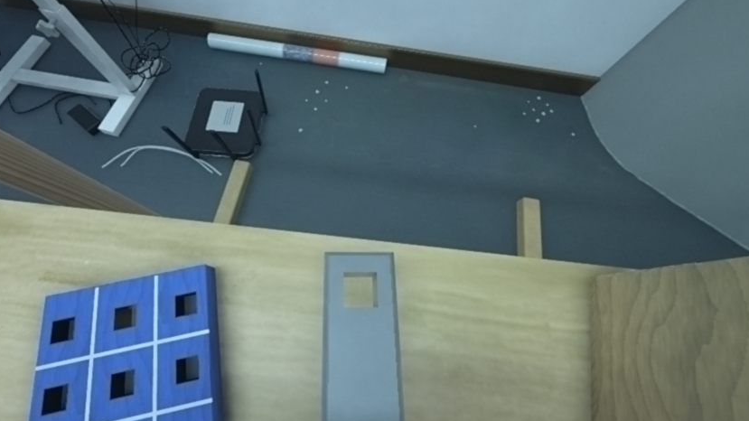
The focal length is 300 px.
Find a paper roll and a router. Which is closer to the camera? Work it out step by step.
Paper roll: pixel (230, 44), depth ≈ 100.5 cm
Router: pixel (239, 123), depth ≈ 89.4 cm
Comparison: 89.4 < 100.5
Answer: router
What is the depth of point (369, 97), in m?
0.979
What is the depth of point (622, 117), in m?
0.853
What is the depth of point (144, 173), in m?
0.875
